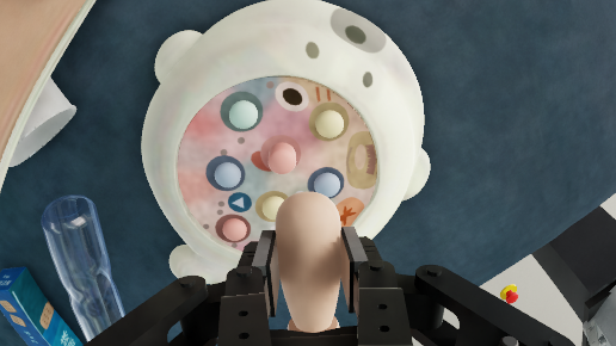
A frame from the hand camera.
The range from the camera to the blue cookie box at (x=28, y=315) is 0.310 metres.
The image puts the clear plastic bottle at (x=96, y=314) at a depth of 0.295 metres.
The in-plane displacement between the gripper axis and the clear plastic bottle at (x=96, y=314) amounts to 0.211 metres left and 0.123 metres down.
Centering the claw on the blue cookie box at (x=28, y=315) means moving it 0.334 metres left and 0.146 metres down.
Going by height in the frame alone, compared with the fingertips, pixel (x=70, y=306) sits lower.
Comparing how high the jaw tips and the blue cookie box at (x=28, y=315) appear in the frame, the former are higher.
